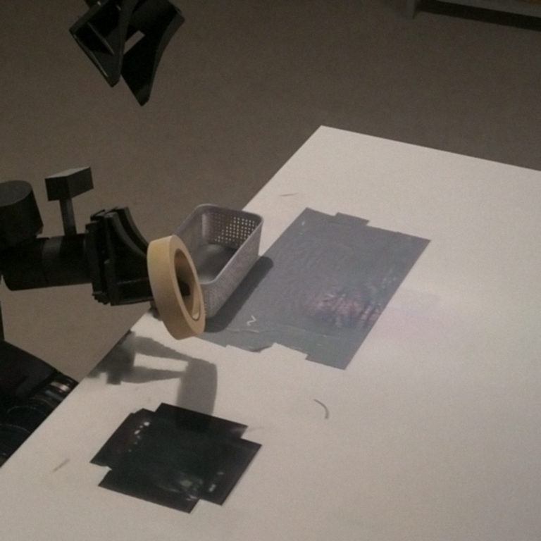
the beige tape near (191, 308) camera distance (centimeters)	129
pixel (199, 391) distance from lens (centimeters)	130
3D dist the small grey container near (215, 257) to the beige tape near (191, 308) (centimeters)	25
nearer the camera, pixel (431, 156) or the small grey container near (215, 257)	small grey container near (215, 257)
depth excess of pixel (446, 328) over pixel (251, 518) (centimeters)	28
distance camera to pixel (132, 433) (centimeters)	124
